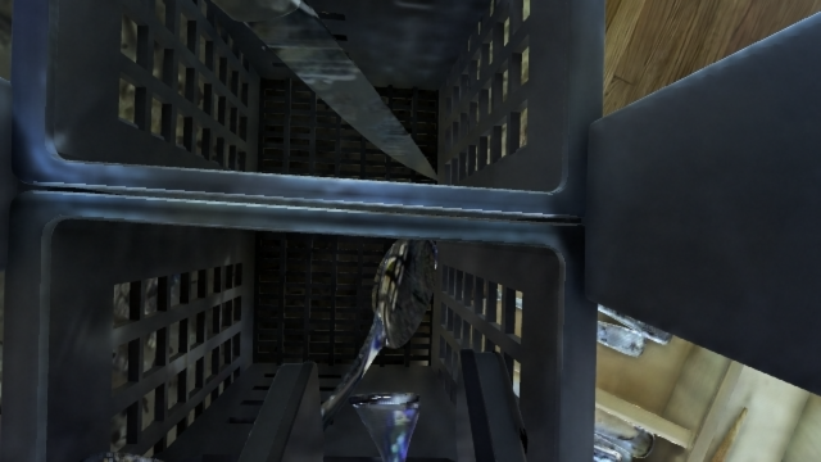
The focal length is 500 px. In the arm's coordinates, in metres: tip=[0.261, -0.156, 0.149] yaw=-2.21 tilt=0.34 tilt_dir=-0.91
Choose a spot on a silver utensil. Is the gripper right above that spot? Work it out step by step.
Silver utensil: at (416, 267)
Spot straight below the gripper: (378, 328)
Gap right in the picture ≈ 0.017 m
Gap up in the picture ≈ 0.017 m
Picture right, in the arm's axes = (cos(yaw), sin(yaw)) = (cos(-2.21), sin(-2.21)) = (-0.597, -0.803)
Picture up, in the arm's axes = (-sin(yaw), cos(yaw)) = (0.803, -0.597)
Move = gap right × picture right + gap up × picture up = 0.017 × (-0.597, -0.803) + 0.017 × (0.803, -0.597) = (0.004, -0.024) m
Goal = tip + move = (0.261, -0.156) + (0.004, -0.024) = (0.265, -0.180) m
Distance to move = √(0.004² + (-0.024)²) = 0.024 m
Lined up (within 0.02 m)? 0.024 ≥ 0.02, so no
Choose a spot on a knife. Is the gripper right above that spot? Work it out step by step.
Knife: at (290, 36)
Spot straight below the gripper: (378, 328)
Gap right in the picture ≈ -0.022 m
Gap up in the picture ≈ 0.080 m
Picture right, in the arm's axes = (cos(yaw), sin(yaw)) = (cos(-2.21), sin(-2.21)) = (-0.597, -0.803)
Picture up, in the arm's axes = (-sin(yaw), cos(yaw)) = (0.803, -0.597)
Move = gap right × picture right + gap up × picture up = -0.022 × (-0.597, -0.803) + 0.080 × (0.803, -0.597) = (0.077, -0.030) m
Goal = tip + move = (0.261, -0.156) + (0.077, -0.030) = (0.338, -0.186) m
Distance to move = √(0.077² + (-0.030)²) = 0.083 m
Lined up (within 0.02 m)? 0.083 ≥ 0.02, so no
